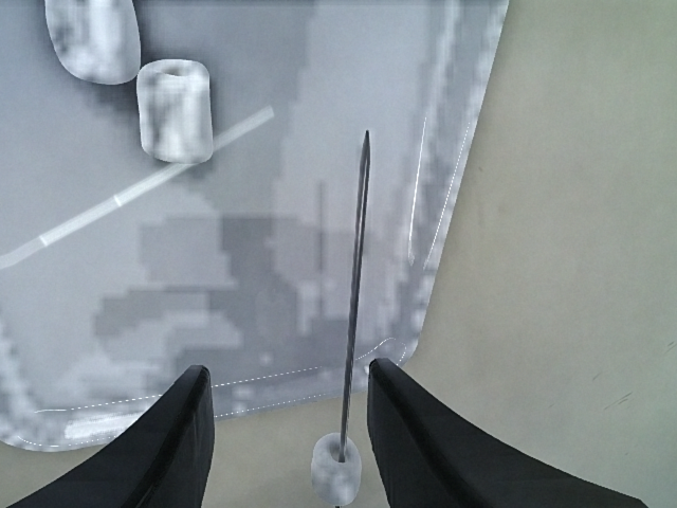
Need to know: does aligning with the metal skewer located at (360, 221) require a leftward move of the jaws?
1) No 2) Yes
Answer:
1)
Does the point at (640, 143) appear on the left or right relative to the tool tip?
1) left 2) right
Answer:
2)
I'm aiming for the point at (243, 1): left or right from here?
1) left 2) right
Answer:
1)
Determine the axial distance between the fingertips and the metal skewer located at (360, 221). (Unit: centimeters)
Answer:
1.0 centimeters
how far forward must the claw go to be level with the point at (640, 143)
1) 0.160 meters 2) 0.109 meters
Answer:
2)
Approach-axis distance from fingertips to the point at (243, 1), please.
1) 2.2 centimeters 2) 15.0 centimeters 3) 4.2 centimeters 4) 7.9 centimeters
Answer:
3)
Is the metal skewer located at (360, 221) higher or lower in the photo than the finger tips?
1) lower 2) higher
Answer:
2)
